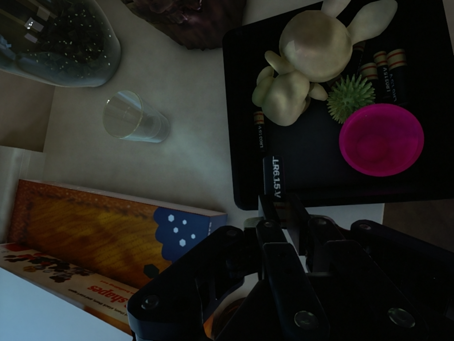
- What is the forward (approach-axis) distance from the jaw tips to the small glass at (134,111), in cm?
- 15.4 centimetres
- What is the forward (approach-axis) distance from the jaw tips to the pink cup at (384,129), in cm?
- 7.3 centimetres
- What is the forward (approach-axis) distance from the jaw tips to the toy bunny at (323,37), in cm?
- 6.0 centimetres
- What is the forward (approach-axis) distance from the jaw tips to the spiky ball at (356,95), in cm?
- 6.9 centimetres
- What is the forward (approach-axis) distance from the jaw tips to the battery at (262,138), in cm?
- 10.5 centimetres
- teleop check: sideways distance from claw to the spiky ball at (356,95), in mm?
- 77 millimetres to the right
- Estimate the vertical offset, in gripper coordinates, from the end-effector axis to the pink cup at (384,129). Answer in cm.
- 4.1 centimetres up
